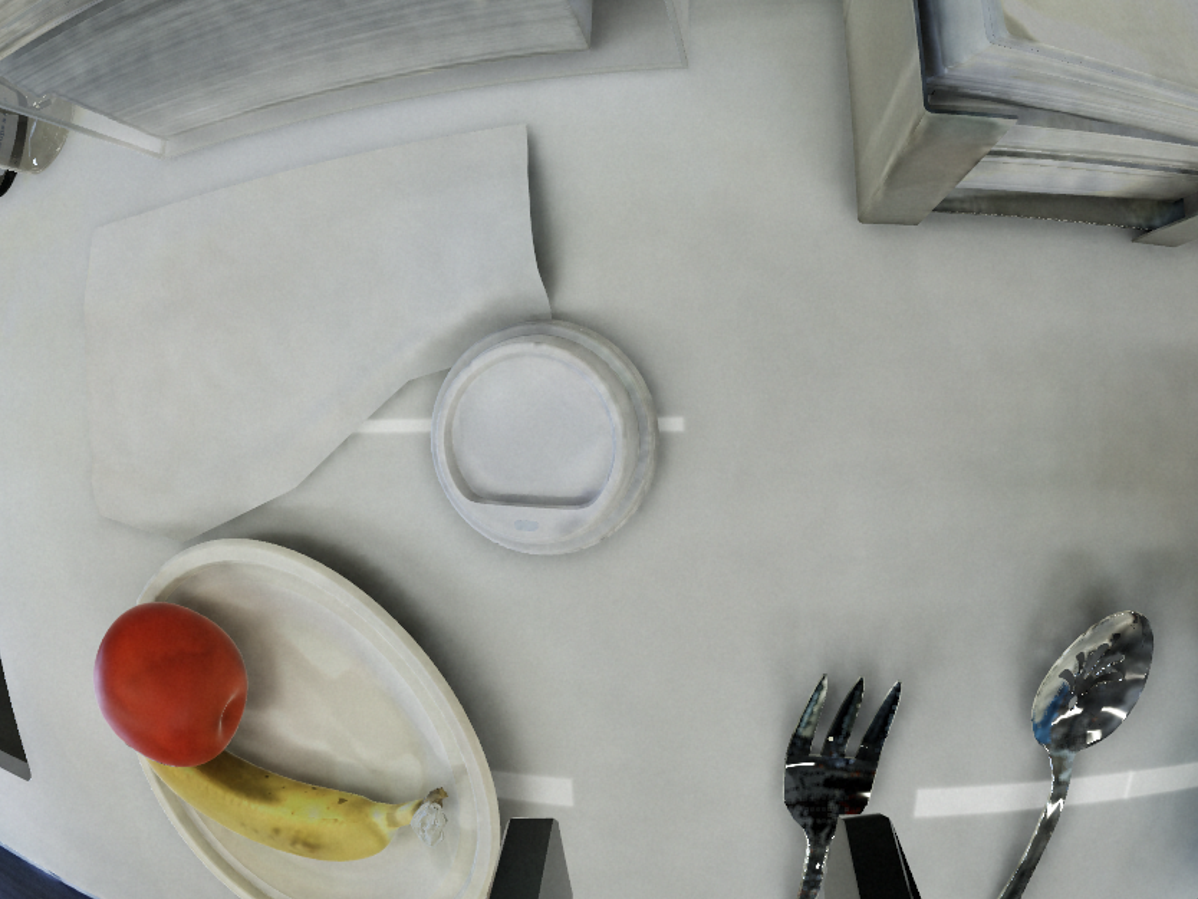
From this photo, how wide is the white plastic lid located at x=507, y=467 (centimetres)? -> 8.7 cm
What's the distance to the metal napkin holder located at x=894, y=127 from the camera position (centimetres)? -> 18.4 cm
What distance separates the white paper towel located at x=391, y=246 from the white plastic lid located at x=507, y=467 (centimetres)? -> 10.7 cm
